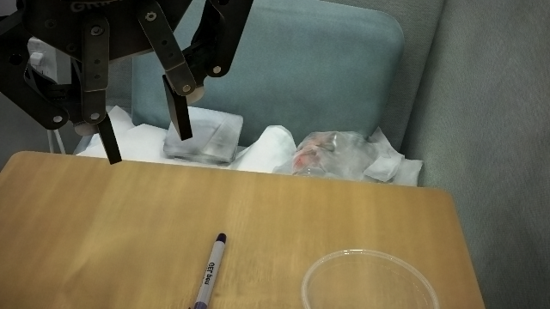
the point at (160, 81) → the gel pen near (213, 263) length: 67.7 cm
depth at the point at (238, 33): 33.9 cm
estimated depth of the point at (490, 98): 88.2 cm
